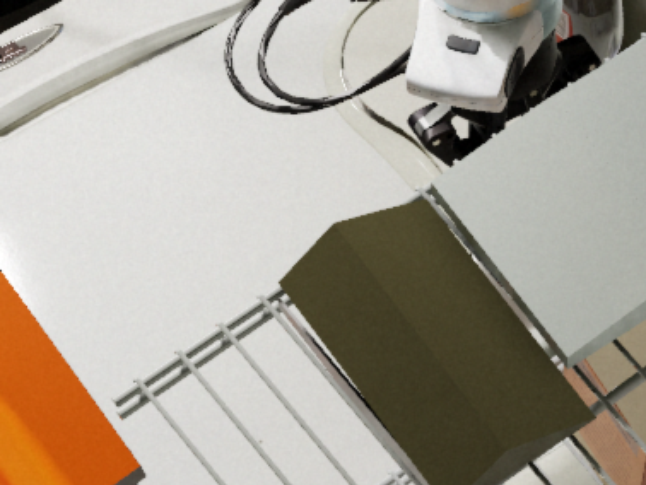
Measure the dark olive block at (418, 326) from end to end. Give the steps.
Real size ≈ 15.5 cm
Edges: (340, 221), (523, 466)
Size in the image = √((523 − 340)² + (466 − 221)²) = 306 px
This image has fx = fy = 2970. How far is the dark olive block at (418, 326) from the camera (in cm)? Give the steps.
Distance = focal length × real size / size in the image = 2970 × 15.5 / 306 = 150.4 cm
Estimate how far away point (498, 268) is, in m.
1.51
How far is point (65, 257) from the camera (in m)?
2.27
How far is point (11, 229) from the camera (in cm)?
227.4
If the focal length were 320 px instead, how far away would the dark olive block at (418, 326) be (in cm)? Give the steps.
Distance = focal length × real size / size in the image = 320 × 15.5 / 306 = 16.2 cm
